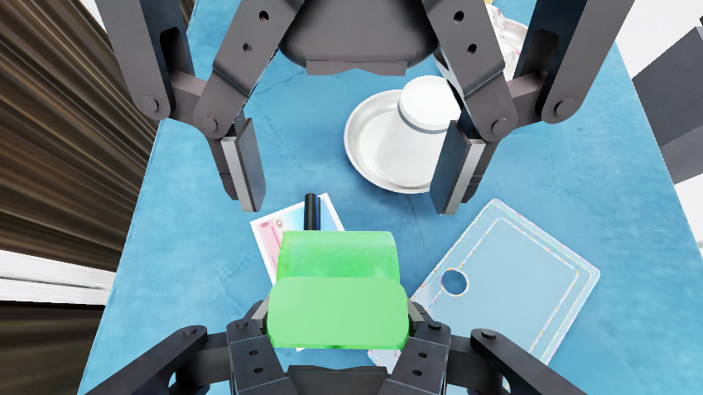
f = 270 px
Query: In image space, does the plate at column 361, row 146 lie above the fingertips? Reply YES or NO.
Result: YES.
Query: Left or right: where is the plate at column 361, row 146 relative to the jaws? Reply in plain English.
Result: Relative to my fingers, the plate at column 361, row 146 is on my right.
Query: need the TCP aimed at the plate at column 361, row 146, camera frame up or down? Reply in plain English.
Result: To point straight at the plate at column 361, row 146, the robot's hand shifts in its camera picture up.
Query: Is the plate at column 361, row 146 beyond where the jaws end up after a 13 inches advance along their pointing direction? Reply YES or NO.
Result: NO
